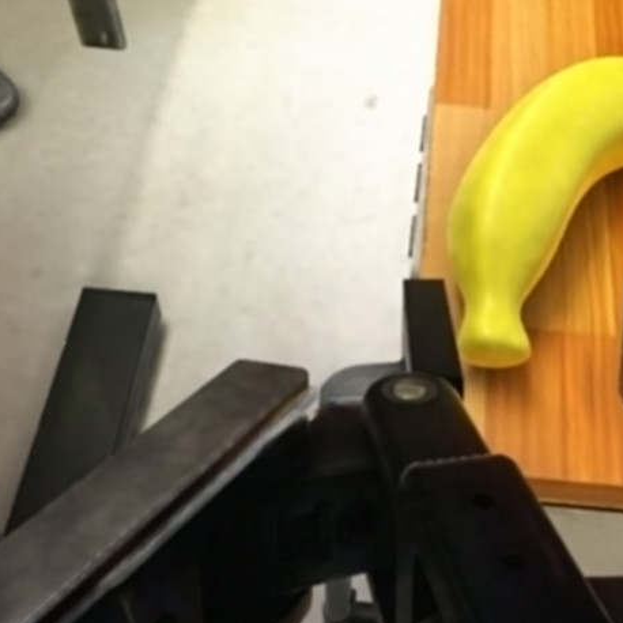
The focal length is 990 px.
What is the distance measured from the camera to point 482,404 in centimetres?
21.8

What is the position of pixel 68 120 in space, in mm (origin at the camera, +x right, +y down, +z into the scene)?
(-253, -201, 1042)

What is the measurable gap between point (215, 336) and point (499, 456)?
31.61 inches

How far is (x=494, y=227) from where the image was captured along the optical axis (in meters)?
0.21

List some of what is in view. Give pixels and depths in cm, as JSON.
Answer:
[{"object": "yellow toy banana", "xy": [494, 245], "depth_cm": 20.9}]

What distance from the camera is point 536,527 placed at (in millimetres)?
90

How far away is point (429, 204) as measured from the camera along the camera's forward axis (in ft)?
0.81

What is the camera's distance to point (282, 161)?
1.01 metres

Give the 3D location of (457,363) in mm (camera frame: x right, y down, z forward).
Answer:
(20, 7, 134)

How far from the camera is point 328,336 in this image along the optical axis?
0.89 m

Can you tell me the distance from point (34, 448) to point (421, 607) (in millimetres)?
742

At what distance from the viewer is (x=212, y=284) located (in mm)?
927

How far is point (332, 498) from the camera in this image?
0.12 meters
